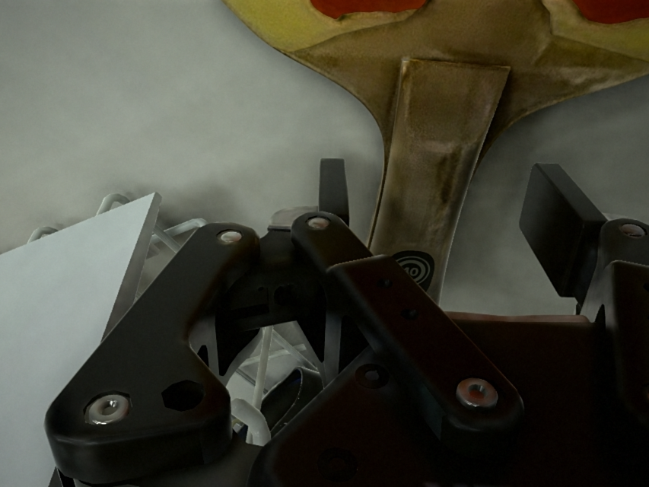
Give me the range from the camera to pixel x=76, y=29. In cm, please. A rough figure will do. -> 15 cm.
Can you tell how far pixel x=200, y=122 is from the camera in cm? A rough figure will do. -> 17 cm.
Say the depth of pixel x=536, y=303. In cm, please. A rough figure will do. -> 23 cm.
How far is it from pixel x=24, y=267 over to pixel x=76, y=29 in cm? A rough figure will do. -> 7 cm.
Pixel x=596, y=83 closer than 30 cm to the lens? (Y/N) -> Y.
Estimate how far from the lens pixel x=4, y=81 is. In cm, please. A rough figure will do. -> 16 cm.
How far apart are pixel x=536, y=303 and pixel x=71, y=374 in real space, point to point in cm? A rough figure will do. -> 18 cm.
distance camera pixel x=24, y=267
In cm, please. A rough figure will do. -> 16 cm.
